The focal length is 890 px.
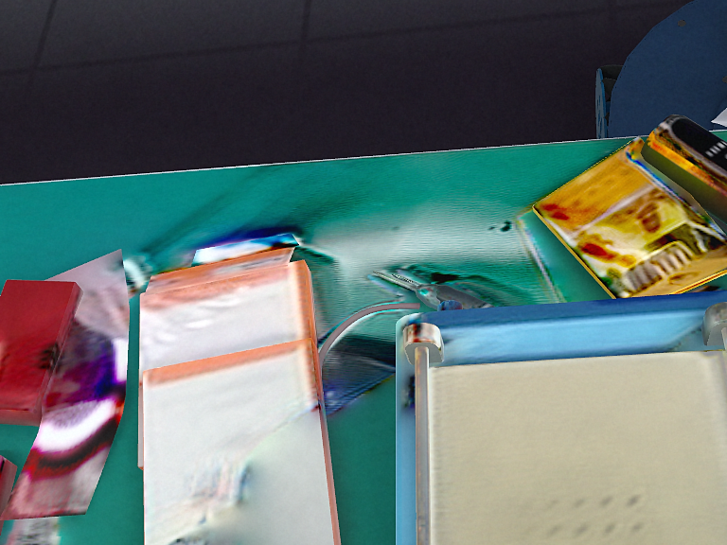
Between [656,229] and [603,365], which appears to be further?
[656,229]

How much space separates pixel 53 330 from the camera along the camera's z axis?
1.719 ft

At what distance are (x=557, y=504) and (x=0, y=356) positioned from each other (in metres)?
0.341

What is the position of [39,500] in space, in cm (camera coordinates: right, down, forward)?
(-17.7, 12.4, 48.7)

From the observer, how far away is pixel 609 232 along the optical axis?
1.612 ft

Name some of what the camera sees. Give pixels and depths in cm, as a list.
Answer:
- translucent plastic packaging (101, 330): 53.7 cm

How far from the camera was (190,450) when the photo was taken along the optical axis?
46.0 centimetres

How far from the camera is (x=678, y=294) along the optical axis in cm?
38.6

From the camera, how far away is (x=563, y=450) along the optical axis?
0.347m

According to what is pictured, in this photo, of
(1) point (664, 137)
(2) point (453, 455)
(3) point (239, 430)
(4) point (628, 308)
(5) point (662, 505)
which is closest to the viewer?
(5) point (662, 505)

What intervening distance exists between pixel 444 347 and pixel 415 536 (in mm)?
83

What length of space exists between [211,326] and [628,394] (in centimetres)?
25.0

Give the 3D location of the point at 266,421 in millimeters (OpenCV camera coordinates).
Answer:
(-50, 77, 461)

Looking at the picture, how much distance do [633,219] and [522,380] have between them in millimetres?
167

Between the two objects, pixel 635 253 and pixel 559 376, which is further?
pixel 635 253

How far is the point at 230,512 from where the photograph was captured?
0.441 m

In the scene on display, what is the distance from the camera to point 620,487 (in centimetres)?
33.6

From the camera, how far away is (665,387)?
35.2 centimetres
